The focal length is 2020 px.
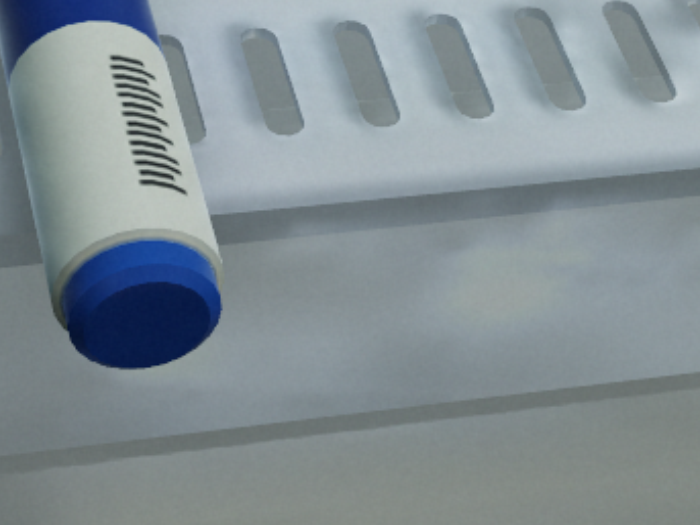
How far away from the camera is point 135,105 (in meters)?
0.196

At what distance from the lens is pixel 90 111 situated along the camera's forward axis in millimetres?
195

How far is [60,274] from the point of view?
0.611 feet

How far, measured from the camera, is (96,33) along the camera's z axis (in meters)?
0.202

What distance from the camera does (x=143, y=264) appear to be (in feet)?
0.600

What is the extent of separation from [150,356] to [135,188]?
0.016 metres

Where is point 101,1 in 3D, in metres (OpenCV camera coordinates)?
(-0.025, -0.026, 0.206)

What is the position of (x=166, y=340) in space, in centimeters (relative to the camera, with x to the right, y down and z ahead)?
(-1.7, 0.7, 18.9)

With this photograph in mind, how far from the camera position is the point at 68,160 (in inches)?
7.55

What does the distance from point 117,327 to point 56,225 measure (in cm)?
1.1

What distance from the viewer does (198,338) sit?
19.0 cm

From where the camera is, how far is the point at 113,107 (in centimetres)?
19.5
